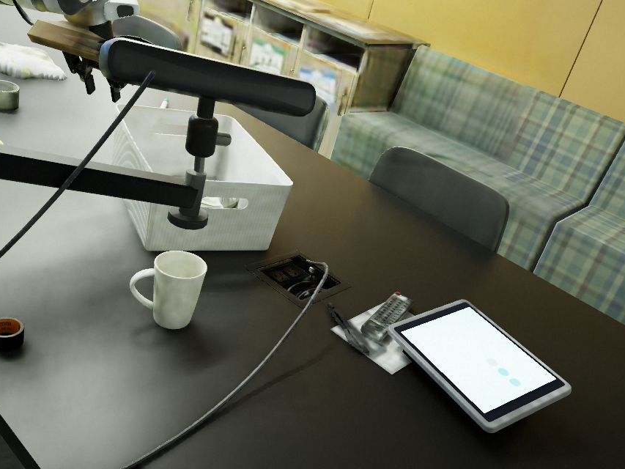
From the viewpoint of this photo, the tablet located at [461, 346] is 1071 millimetres away.
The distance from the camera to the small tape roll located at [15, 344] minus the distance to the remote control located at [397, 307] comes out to -340 millimetres.
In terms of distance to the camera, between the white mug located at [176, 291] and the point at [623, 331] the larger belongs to the point at [623, 331].
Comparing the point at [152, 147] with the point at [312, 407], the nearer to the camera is the point at [312, 407].
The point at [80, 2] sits 984 millimetres from the camera.
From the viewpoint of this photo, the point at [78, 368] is 871 millimetres away.
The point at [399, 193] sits 1841 millimetres from the camera.
